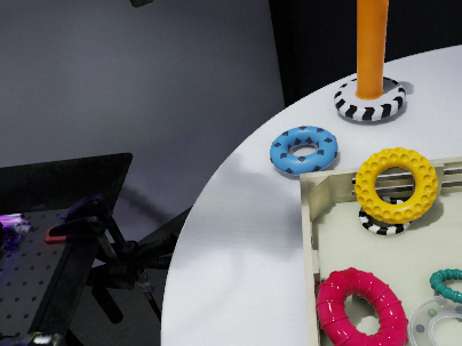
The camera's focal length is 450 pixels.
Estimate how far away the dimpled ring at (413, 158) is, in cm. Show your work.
Actual span ≈ 8.7 cm
Edge pixels: (396, 147), (396, 223)
Span in pixels = 223 - 147 = 76 px
Distance = focal length * actual span / span in pixels = 450 * 8.7 / 76 = 51.5 cm
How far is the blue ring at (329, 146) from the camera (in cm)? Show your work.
Actual span ≈ 9.5 cm
Edge pixels: (270, 156), (337, 143)
Span in pixels = sqrt((337 - 270)^2 + (156 - 143)^2) = 68 px
Distance = focal length * actual span / span in pixels = 450 * 9.5 / 68 = 62.9 cm
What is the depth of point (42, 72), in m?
1.555
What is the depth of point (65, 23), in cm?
152.0
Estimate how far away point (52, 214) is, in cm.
70.1
